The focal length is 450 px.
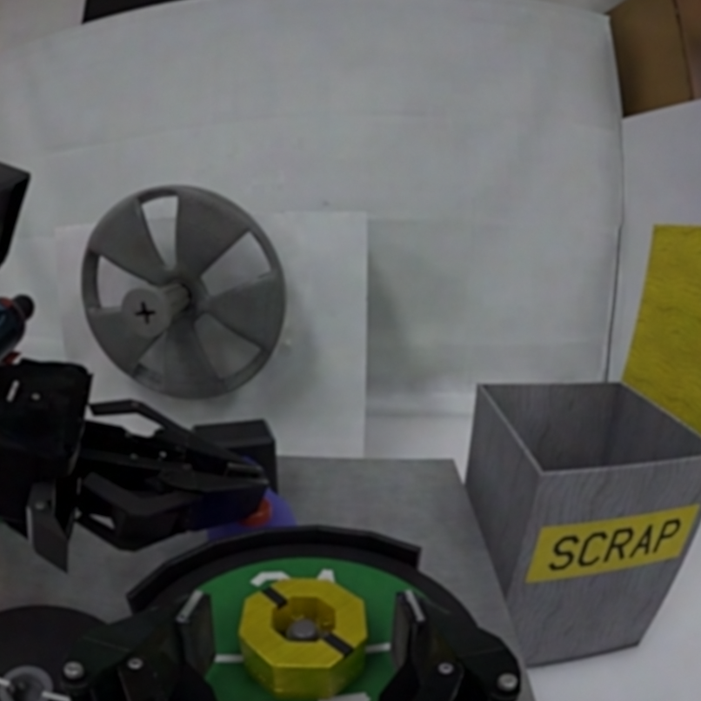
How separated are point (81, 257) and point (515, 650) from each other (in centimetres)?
73.2

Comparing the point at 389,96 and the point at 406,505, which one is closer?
the point at 406,505

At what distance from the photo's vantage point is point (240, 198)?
3.116 ft

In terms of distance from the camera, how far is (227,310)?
0.539 meters

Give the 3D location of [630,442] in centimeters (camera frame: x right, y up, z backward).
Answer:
(30.6, -10.2, -41.9)

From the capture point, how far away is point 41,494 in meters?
0.156

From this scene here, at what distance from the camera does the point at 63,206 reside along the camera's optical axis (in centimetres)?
95.2

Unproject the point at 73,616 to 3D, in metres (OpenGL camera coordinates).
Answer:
(-0.166, -0.166, -0.204)

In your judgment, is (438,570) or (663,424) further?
(663,424)

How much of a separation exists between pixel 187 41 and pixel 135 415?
0.873 metres

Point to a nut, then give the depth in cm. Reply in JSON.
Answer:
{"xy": [297, 597], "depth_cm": 14.4}

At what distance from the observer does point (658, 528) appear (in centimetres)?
28.7

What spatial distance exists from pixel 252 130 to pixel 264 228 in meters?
0.466

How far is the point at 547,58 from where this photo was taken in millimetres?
842

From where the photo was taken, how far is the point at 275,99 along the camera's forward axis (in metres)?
0.889

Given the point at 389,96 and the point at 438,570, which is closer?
the point at 438,570

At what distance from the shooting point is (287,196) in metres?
0.948

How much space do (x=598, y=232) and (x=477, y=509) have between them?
0.834 meters
